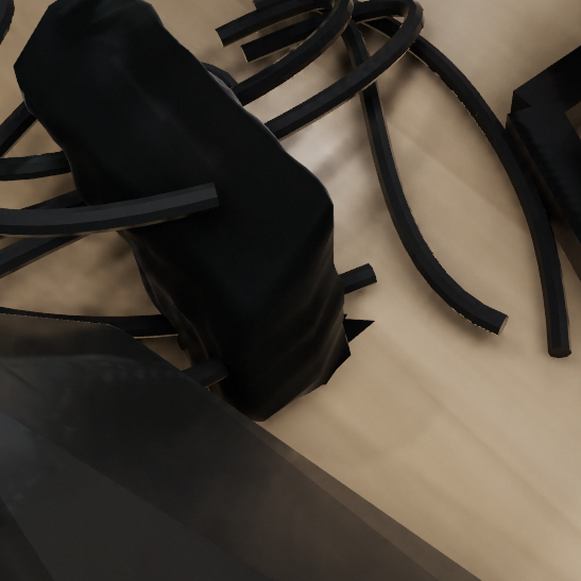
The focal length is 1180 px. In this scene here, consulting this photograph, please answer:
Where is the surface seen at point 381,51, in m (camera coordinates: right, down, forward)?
(0.015, -0.039, 0.191)

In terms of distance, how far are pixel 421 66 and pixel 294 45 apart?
0.02m

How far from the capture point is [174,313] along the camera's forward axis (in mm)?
176

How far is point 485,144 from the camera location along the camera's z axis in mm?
201

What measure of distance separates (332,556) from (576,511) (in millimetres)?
59

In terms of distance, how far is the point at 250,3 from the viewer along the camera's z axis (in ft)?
0.73

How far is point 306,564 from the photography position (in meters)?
0.12

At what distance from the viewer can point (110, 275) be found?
7.57 inches

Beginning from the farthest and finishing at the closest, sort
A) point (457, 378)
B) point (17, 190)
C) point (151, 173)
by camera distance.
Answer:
point (17, 190)
point (457, 378)
point (151, 173)

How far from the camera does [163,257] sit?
16.2cm

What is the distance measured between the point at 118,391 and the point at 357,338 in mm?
58

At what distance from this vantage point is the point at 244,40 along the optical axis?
0.22m

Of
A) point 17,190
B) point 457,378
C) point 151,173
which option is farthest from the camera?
point 17,190

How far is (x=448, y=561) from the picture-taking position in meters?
0.13

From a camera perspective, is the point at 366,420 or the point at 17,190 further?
the point at 17,190

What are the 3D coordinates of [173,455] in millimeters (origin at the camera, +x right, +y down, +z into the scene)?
(-12, 17, 124)

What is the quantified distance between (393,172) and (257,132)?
41 mm

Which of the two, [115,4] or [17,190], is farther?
[17,190]

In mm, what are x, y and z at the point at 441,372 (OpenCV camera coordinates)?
(23, 12, 179)

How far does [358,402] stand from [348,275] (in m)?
0.02

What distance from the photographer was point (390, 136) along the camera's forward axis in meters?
0.20

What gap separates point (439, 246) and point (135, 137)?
5.8 cm
